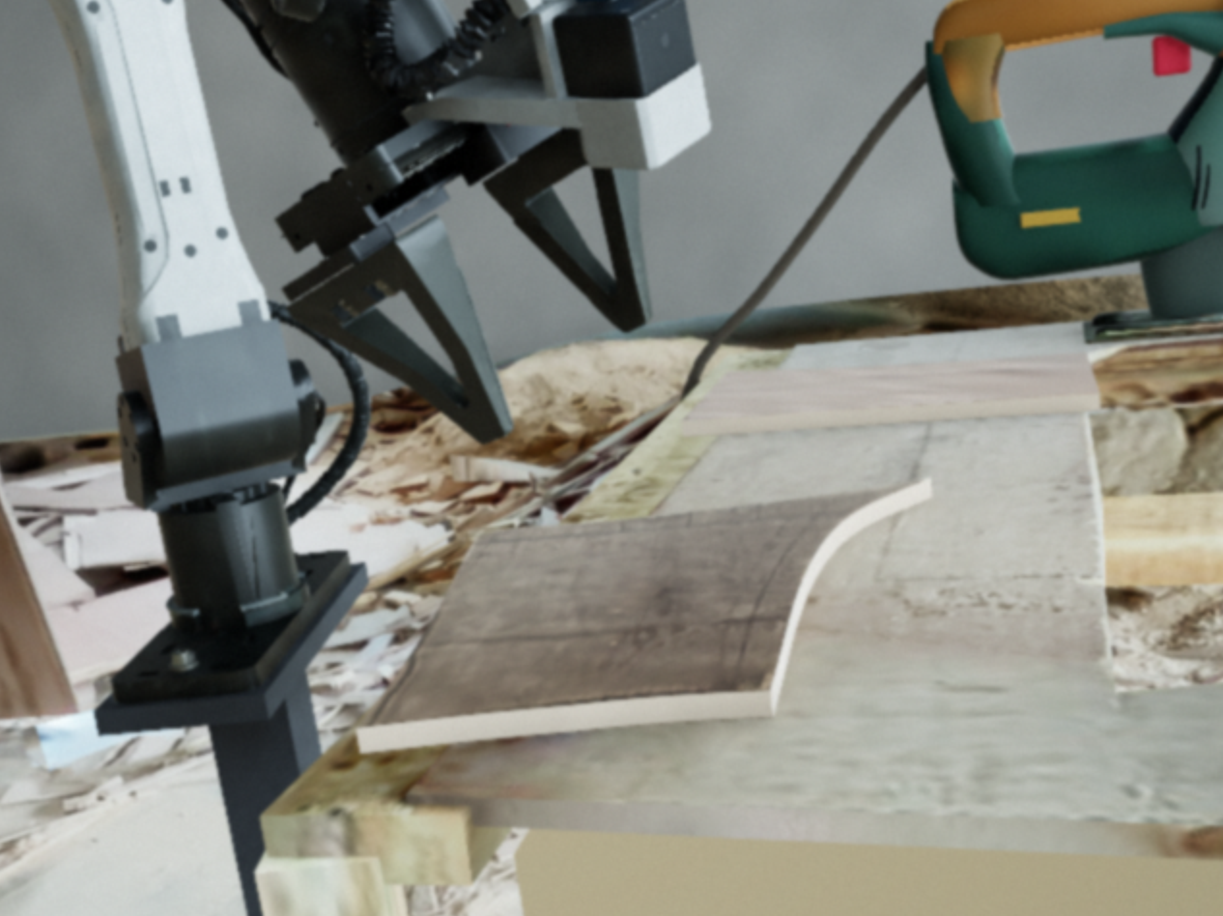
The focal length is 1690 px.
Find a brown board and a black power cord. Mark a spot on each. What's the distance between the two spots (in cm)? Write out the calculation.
Brown board: pixel (526, 661), depth ≈ 55.4 cm
Black power cord: pixel (704, 356), depth ≈ 108.8 cm
Offset in the image plane ≈ 20.3 cm
Depth offset = 108.8 − 55.4 = 53.4 cm
Straight-line distance = √(offset in the image plane² + depth offset²) = √(20.3² + 53.4²) = 57.1 cm
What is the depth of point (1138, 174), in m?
0.96
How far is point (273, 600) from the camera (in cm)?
81.5
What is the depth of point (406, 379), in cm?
56.5
